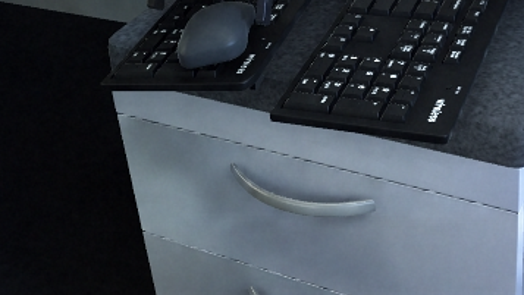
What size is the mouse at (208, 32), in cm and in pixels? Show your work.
Physical size ≈ 5.1 cm
Opposite edges: (185, 26), (246, 44)
Size in the image = sqrt((246 - 185)^2 + (44 - 26)^2) = 64 px
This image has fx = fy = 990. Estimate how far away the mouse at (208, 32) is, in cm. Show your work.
Distance from the camera = focal length * physical size / size in the image = 990 * 5.1 / 64 = 78.9 cm
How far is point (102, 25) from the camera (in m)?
2.099
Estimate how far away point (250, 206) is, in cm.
89.9
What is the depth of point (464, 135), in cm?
73.8
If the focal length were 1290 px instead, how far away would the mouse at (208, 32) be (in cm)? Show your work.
Distance from the camera = focal length * physical size / size in the image = 1290 * 5.1 / 64 = 102.8 cm
